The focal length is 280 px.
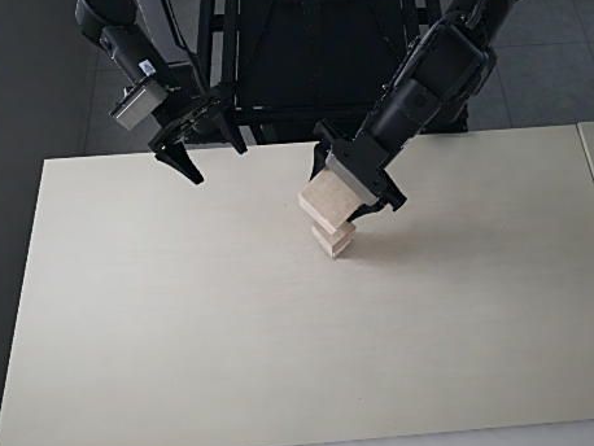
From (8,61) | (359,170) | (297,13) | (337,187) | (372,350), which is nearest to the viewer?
(359,170)

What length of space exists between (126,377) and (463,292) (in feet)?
2.513

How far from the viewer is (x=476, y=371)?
531 millimetres

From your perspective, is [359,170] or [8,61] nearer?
[359,170]

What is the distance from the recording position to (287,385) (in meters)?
0.580

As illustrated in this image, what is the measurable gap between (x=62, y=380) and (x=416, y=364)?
2.497 feet

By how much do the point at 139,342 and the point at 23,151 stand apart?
137.6 centimetres

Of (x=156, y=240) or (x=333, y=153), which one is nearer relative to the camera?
(x=333, y=153)

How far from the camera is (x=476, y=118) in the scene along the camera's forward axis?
157.0 cm

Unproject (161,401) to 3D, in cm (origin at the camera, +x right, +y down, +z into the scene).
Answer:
(-27.6, 38.2, 60.8)

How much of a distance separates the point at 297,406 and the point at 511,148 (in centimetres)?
81.6

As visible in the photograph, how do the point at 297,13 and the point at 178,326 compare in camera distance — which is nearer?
the point at 178,326

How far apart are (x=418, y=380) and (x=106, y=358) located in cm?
67.7

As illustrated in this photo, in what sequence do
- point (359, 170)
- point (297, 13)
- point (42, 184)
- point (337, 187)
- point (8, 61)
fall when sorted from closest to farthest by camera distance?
point (359, 170) < point (337, 187) < point (42, 184) < point (297, 13) < point (8, 61)

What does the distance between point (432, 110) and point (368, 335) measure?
46.7 centimetres

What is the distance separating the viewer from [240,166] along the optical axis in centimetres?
77.4

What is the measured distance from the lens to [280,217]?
2.337 feet

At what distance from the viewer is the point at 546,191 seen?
25.23 inches

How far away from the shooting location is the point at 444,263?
2.027 ft

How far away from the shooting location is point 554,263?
58.1 cm

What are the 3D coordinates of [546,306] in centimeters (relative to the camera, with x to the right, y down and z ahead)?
(57.2, 19.1, 55.2)

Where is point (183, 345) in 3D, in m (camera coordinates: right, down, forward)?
(-0.239, 0.276, 0.641)

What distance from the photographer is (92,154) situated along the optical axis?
1797mm
